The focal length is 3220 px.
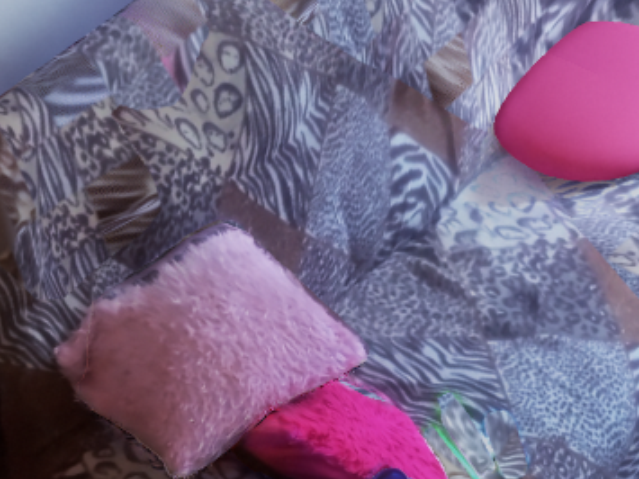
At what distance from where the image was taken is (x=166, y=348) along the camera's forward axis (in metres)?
4.585

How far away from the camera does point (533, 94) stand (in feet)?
17.422

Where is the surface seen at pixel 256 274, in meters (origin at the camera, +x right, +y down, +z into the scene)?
(-0.092, 0.051, 4.703)

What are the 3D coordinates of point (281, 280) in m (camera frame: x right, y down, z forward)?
(-0.055, 0.059, 4.722)

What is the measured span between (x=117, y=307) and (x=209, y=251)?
0.550 feet

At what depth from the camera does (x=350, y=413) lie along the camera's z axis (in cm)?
467.0

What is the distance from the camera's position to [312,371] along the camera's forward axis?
4.615 m

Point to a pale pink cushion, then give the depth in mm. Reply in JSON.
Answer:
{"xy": [200, 307], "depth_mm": 4620}

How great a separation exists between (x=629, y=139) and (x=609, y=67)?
0.529ft

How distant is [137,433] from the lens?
4.574 meters

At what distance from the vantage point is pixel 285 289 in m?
4.692

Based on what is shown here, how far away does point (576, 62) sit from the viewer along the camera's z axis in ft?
17.592

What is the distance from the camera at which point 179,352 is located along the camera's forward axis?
4.574m
